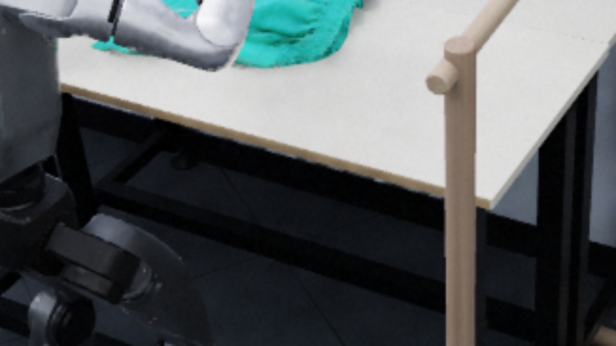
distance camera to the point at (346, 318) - 2.6 m
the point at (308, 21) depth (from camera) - 2.0 m
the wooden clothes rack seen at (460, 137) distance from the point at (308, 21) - 0.7 m
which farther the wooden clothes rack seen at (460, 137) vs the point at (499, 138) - The point at (499, 138)
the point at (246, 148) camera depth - 3.0 m
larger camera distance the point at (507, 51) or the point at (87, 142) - The point at (87, 142)
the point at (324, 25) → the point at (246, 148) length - 1.1 m
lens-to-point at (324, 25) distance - 1.9 m
